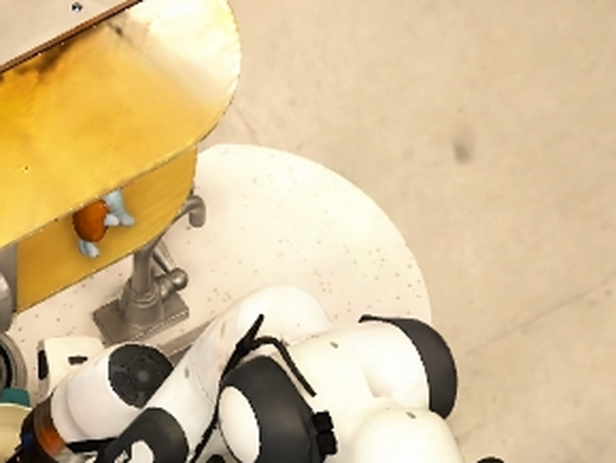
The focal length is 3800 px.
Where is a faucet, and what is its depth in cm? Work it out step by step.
Location: (124, 323)
Edge pixels: (99, 331), (167, 292)
Size in pixels = sqrt((167 - 99)**2 + (331 - 292)**2) = 78 px
True size ~ 8.5 cm
Distance = focal length * true size / size in pixels = 3800 * 8.5 / 78 = 414.1 cm
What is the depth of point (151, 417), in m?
3.442
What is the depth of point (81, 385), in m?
3.619
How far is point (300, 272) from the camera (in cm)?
406.1
